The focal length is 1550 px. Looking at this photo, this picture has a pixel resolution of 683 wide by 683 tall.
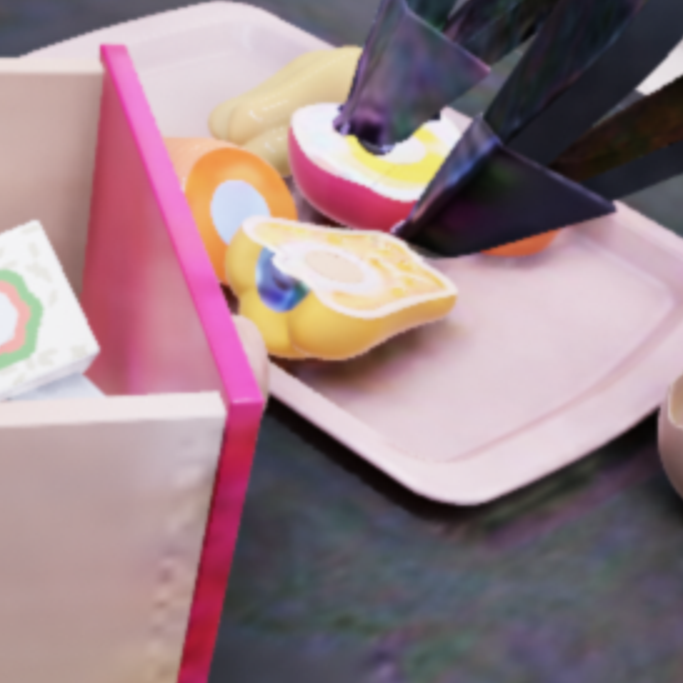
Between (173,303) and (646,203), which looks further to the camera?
(646,203)

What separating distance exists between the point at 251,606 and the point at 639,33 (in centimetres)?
15.3

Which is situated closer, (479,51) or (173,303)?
(173,303)

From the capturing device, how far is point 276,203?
41.9 centimetres

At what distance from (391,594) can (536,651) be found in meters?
0.034

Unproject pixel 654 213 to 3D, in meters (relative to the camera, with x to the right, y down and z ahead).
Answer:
(0.097, -0.040, 0.497)

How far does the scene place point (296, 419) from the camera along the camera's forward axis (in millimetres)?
387

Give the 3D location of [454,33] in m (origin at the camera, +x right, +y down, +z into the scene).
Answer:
(0.022, -0.060, 0.311)

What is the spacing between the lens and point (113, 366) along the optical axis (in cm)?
31.7

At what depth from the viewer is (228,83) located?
512 millimetres

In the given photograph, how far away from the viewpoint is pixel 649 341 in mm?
432

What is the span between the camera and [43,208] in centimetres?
33.2

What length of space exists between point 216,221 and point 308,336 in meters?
0.048

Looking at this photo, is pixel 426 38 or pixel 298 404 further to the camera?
pixel 298 404

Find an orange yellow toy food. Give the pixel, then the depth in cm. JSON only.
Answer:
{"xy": [326, 271], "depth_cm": 39.2}

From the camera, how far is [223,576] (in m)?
0.260

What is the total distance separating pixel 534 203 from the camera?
0.275 m

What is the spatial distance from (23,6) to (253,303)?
0.202 meters
